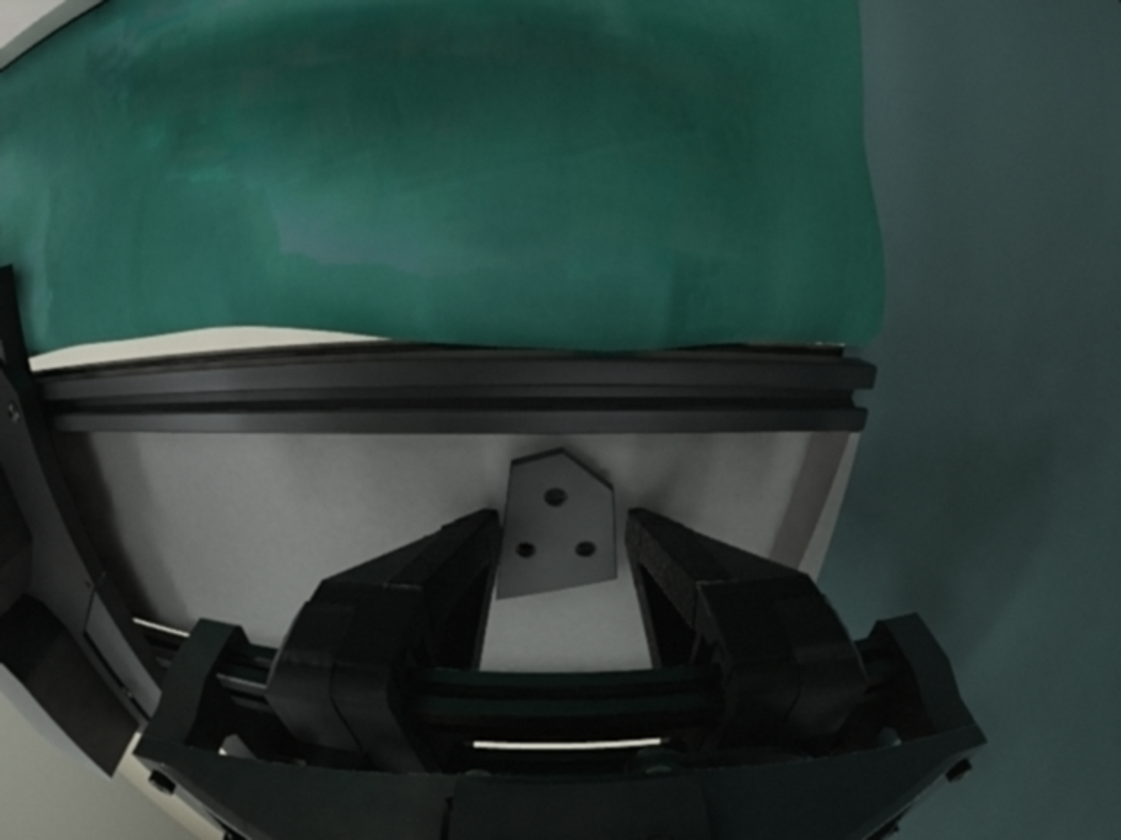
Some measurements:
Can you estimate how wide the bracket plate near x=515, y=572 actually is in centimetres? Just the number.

3.5

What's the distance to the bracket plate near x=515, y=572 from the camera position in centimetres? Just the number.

15.9

